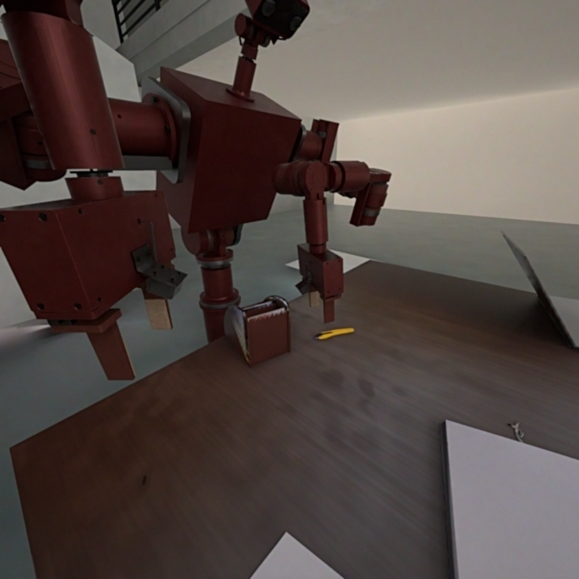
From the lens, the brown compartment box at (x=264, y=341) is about 556mm away.
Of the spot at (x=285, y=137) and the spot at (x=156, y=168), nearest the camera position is the spot at (x=156, y=168).
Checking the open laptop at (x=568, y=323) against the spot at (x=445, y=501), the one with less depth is the spot at (x=445, y=501).
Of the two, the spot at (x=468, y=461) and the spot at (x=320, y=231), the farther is the spot at (x=320, y=231).
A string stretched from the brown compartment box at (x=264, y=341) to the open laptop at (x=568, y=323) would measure 779mm.
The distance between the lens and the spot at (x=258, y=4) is 456mm.
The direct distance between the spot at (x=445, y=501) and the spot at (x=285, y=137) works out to 765mm.
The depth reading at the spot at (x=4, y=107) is 328mm.
